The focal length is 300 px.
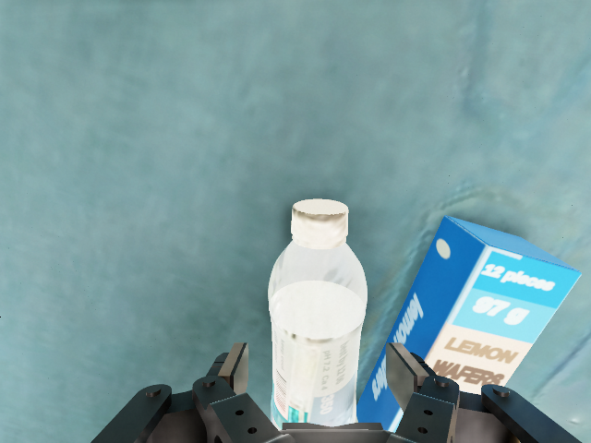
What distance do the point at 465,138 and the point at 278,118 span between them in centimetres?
11.1

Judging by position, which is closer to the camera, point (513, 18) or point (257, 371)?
point (513, 18)

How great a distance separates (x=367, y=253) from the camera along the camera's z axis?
0.674ft

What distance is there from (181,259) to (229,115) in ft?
0.332

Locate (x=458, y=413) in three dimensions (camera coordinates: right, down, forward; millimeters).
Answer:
(58, 68, 108)

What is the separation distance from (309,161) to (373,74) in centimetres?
5.9

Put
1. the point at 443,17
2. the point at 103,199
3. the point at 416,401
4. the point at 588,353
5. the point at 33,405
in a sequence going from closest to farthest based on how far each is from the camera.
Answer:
the point at 416,401, the point at 443,17, the point at 103,199, the point at 588,353, the point at 33,405

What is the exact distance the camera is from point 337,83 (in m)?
0.170

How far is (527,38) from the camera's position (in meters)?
0.161

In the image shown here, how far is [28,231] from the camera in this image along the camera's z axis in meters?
0.202

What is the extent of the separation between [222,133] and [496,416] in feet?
0.587

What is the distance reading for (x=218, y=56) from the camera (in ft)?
0.543

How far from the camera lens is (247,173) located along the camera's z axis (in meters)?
0.188

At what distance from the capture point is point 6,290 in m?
0.218

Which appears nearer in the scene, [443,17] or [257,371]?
[443,17]

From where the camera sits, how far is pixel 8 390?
0.824 feet

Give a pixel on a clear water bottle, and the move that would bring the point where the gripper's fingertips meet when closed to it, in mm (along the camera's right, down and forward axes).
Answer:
(329, 335), offset (6, -14, -3)

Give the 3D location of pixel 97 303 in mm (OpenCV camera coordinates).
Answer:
(-144, 59, 221)
